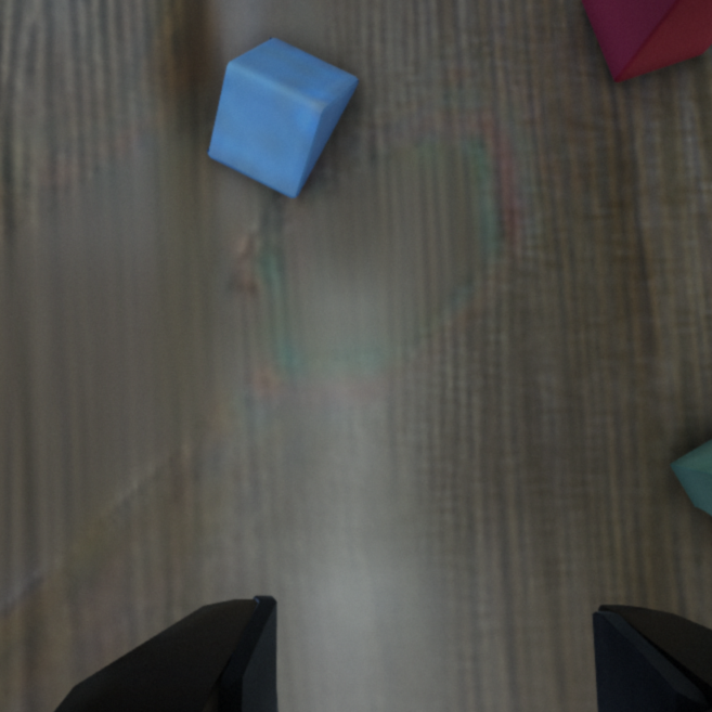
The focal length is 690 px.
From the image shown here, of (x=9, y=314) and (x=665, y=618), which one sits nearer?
(x=665, y=618)

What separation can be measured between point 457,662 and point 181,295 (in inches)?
5.03

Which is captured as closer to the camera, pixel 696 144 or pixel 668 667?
pixel 668 667

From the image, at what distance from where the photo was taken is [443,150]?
202 mm

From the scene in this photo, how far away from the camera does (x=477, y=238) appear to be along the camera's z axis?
0.200 meters

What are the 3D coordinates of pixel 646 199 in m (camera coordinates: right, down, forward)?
(0.086, -0.046, 0.199)

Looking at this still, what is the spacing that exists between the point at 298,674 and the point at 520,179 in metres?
0.152

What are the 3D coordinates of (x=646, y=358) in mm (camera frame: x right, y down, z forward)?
(83, 0, 197)

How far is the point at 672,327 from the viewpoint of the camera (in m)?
0.197

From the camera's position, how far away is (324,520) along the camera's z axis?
19.6 centimetres

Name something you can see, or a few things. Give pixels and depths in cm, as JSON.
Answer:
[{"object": "blue triangular block", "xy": [270, 86], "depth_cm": 18.2}]

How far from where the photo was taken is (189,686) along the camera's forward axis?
0.079 m

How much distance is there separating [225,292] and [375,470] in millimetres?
67

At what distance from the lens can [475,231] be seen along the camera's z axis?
0.200m

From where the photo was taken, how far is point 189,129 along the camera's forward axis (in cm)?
20.4

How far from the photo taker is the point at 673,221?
0.653 ft

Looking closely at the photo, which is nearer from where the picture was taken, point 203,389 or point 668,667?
point 668,667

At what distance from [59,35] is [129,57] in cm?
2.3
